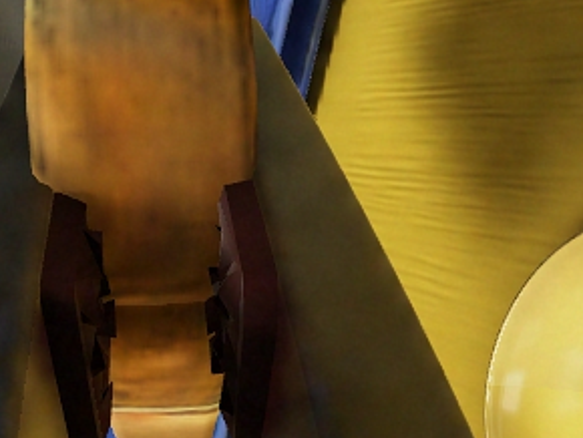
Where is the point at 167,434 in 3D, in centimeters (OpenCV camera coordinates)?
(-1.7, 3.2, 9.4)

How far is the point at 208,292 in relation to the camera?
0.052 meters

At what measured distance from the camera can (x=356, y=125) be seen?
258 mm

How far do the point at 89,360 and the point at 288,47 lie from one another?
25.2 centimetres

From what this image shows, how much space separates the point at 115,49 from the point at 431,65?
20.1 cm

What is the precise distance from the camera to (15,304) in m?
0.032

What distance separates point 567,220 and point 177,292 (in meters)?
0.158

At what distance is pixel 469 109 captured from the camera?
0.213 metres

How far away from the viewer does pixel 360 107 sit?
257mm

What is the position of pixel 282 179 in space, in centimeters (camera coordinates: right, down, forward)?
(-0.1, -0.3, 4.4)

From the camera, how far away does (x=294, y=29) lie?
274mm

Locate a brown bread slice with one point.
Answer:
(159, 171)

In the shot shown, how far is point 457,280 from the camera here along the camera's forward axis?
215mm

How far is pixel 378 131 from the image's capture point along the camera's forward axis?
248mm

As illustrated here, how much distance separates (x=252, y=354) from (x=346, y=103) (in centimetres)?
23.2
